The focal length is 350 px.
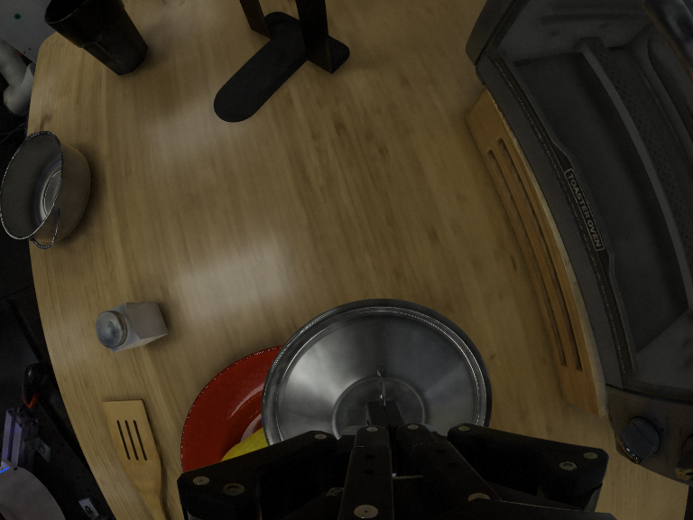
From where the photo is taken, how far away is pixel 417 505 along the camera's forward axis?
0.071 m

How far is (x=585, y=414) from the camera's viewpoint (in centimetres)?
29.1

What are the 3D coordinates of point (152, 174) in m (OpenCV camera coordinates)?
(-0.199, -0.087, 0.317)

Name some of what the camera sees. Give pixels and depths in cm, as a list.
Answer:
- silver pot [39, 197]: 31.6 cm
- small white bottle [116, 331]: 23.6 cm
- wooden slotted stand [538, 228]: 26.9 cm
- black cup [113, 27]: 25.3 cm
- black bookend [232, 103]: 32.1 cm
- wooden slotted spatula [139, 468]: 28.3 cm

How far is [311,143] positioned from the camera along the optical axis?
0.317 meters

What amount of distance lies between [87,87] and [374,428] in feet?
1.613

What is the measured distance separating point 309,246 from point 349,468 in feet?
0.778

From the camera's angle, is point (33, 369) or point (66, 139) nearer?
point (66, 139)

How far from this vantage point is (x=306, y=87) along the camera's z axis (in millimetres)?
322

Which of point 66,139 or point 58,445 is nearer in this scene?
point 66,139

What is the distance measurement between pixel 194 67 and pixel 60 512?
0.650m

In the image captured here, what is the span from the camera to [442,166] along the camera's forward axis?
12.35 inches

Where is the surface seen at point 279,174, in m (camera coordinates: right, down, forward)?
(-0.062, -0.078, 0.315)

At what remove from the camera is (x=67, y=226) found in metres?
0.296

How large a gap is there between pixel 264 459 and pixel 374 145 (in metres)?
0.282

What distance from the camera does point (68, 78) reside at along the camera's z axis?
0.334 metres

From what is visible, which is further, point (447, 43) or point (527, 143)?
point (447, 43)

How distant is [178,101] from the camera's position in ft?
1.062
